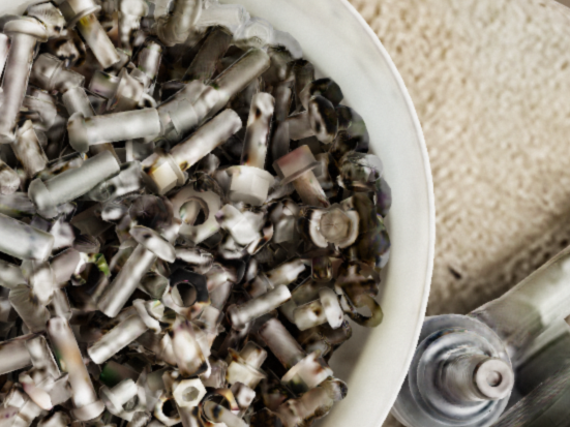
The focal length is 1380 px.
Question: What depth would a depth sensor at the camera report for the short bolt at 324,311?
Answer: 36.1 centimeters

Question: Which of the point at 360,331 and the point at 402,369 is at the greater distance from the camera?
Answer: the point at 360,331

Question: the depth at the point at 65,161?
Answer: 35.2 centimeters

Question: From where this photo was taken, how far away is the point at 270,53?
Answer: 39.4 centimeters

